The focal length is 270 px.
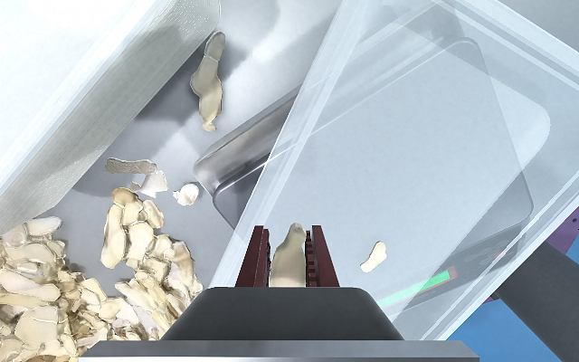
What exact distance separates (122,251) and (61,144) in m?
0.17

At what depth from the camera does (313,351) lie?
0.062ft

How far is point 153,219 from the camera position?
0.28 metres

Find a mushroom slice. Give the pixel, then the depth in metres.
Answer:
(207,85), 0.228 metres

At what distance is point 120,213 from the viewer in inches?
10.69

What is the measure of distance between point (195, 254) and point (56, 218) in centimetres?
14.6

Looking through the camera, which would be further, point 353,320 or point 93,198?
point 93,198

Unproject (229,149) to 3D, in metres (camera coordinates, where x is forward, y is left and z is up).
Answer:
(0.181, 0.040, 0.021)

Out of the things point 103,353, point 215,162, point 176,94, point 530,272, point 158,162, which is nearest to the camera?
point 103,353

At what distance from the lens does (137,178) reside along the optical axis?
0.876 ft

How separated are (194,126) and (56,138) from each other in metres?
0.12

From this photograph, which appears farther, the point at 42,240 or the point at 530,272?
the point at 530,272

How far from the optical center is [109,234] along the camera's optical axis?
27.9 cm

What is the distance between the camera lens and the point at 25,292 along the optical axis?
0.28 meters

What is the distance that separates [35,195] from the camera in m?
0.18

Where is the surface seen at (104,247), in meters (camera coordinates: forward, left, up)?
(0.284, 0.194, -0.070)

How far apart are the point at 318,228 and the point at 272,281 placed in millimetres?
29

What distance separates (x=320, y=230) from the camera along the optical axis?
113 mm
